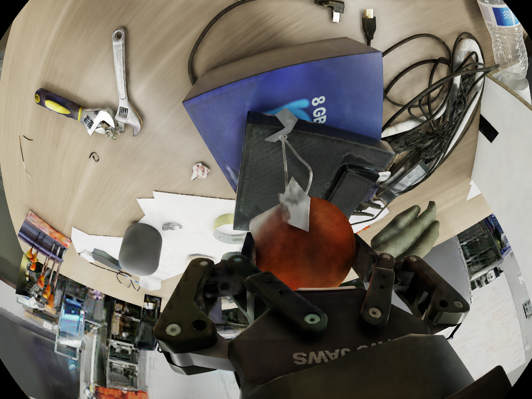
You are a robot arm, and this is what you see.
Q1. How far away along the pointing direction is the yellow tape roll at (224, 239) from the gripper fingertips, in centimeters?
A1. 26.0 cm.

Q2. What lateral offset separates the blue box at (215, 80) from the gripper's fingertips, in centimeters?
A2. Left by 7.4 cm.

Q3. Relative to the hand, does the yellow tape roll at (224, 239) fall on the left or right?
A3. Left.

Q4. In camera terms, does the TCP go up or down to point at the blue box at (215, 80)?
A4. Up.

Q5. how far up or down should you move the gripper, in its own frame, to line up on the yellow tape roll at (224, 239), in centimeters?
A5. Down by 13.1 cm.

